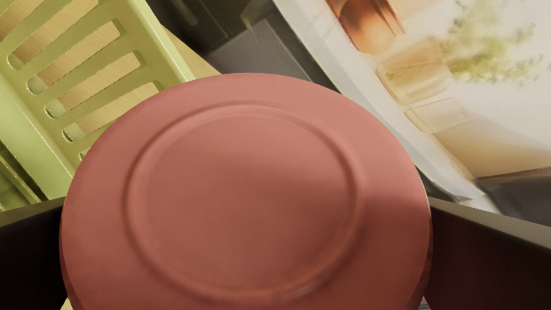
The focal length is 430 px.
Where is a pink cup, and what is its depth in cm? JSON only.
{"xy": [263, 232], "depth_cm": 7.1}
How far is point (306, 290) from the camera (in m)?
0.064
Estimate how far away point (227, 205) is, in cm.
7.5
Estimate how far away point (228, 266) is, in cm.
6.7
